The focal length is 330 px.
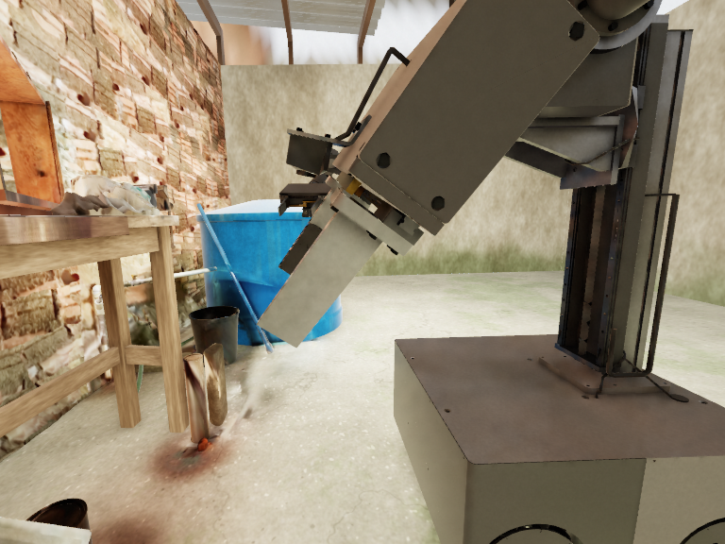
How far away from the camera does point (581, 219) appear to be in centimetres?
84.8

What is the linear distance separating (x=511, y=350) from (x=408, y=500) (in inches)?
19.41

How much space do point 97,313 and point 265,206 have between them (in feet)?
3.170

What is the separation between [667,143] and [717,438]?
1.847 feet

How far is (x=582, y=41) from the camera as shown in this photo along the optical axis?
4.61 inches

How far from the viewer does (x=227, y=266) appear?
5.486 feet

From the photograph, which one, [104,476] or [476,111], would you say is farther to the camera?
[104,476]

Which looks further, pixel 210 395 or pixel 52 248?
pixel 210 395

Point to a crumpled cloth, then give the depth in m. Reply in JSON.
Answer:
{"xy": [111, 208], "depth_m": 0.696}

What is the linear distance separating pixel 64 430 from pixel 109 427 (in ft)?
0.490

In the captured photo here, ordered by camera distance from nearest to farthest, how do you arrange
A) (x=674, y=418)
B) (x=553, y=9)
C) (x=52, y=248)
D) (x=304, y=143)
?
(x=553, y=9)
(x=304, y=143)
(x=52, y=248)
(x=674, y=418)

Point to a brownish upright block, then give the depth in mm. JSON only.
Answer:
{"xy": [221, 408], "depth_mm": 1086}

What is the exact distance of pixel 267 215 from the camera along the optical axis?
1.675 meters

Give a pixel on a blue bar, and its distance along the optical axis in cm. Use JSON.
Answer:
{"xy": [261, 331], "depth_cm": 168.0}

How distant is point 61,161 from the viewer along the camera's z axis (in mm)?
1168

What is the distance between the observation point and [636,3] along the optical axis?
19.67 inches

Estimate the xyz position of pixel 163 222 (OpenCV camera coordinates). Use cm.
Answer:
(-60.0, -14.7, 90.3)

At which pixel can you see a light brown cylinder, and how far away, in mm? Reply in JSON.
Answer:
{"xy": [196, 374], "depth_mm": 968}

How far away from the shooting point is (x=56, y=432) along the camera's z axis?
1009mm

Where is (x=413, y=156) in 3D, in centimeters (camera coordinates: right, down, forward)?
(1.7, -4.2, 12.1)

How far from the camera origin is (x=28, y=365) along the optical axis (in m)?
0.991
